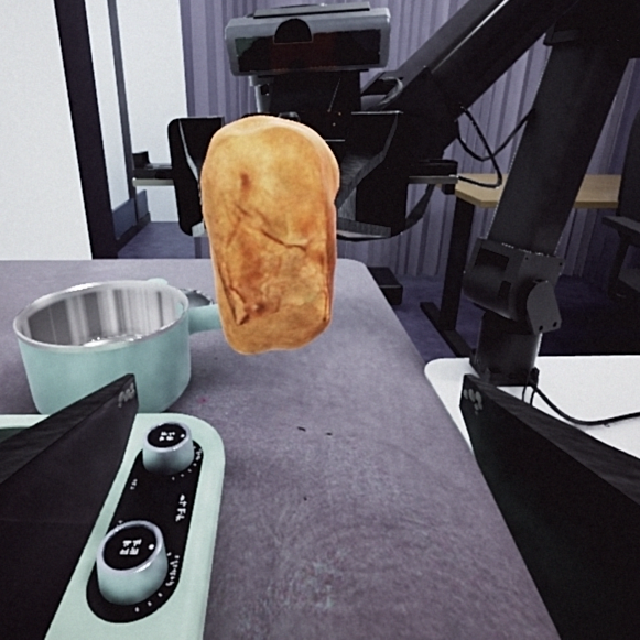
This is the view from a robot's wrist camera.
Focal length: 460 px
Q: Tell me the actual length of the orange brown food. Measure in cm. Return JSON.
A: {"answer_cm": 8.7}
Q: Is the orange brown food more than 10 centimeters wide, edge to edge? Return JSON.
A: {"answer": false}
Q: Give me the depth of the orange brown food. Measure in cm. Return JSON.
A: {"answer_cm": 16.6}
